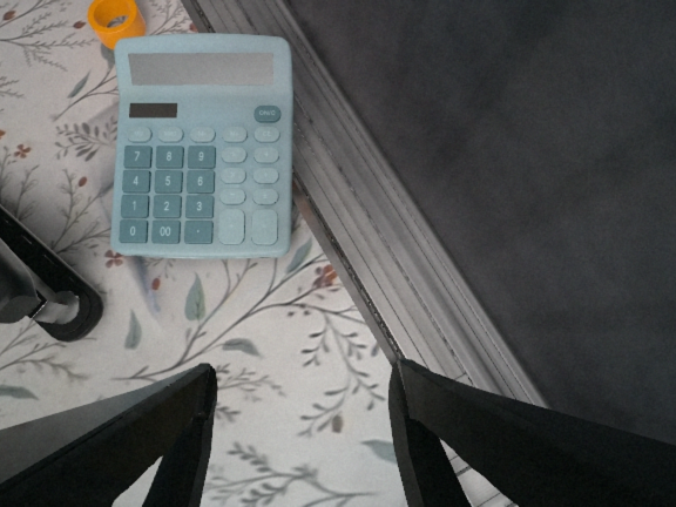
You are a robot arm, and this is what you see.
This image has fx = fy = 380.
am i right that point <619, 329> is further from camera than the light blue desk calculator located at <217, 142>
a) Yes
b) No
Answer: b
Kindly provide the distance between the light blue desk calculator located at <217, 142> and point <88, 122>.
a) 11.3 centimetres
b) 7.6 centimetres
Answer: a
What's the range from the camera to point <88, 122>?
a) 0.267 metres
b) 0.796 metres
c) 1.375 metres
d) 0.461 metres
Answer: a
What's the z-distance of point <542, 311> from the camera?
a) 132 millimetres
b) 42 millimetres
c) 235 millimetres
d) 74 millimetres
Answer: c
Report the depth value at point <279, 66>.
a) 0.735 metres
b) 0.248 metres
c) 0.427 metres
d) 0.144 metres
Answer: b
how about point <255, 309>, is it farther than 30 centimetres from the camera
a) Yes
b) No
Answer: b
